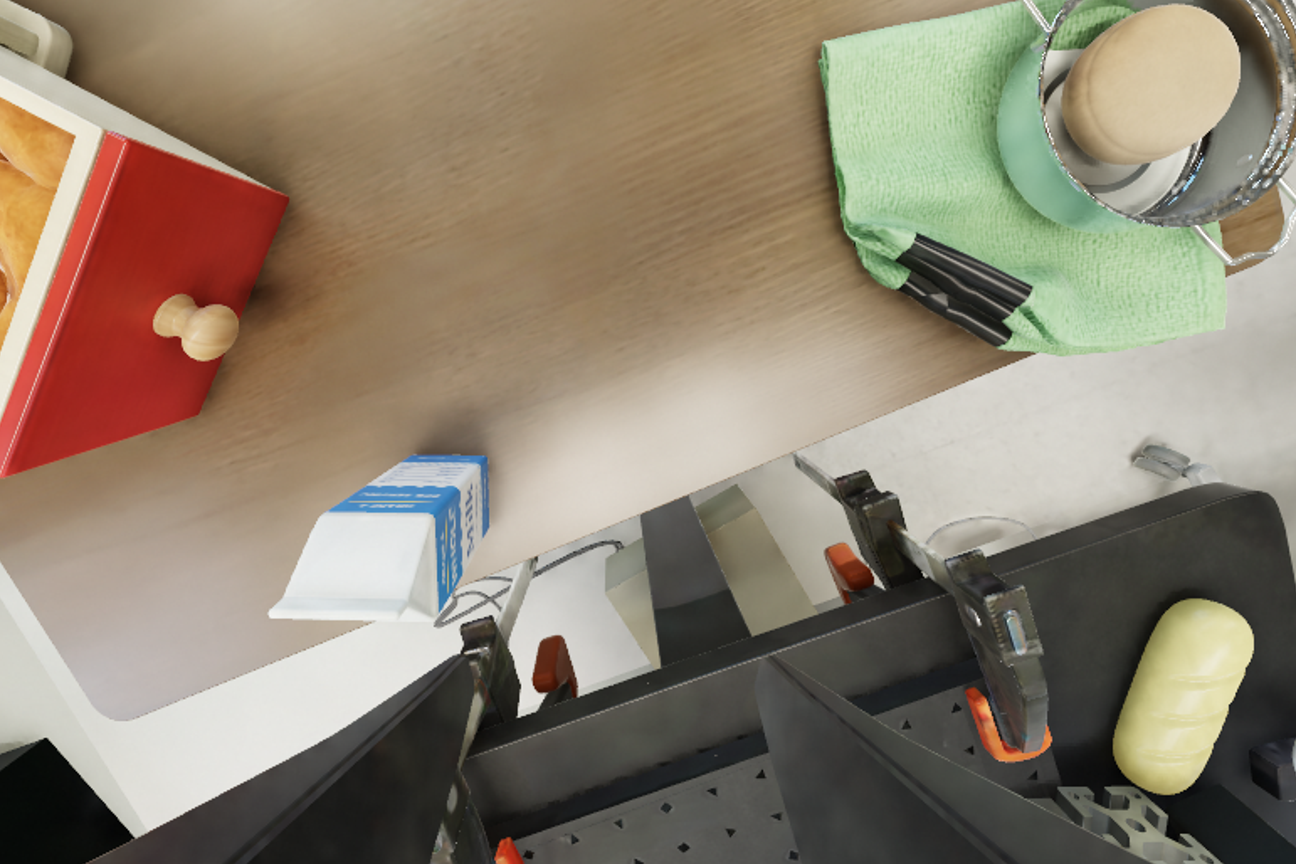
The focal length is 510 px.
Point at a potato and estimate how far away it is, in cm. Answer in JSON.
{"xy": [1133, 68], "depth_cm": 18.0}
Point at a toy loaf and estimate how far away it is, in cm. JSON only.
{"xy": [1159, 728], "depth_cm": 24.2}
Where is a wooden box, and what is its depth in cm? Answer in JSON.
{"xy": [130, 318], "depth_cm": 17.5}
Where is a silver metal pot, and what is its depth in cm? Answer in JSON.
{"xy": [1268, 133], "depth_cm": 18.7}
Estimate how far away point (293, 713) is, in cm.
106.9
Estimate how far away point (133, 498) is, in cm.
25.2
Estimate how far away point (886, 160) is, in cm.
21.2
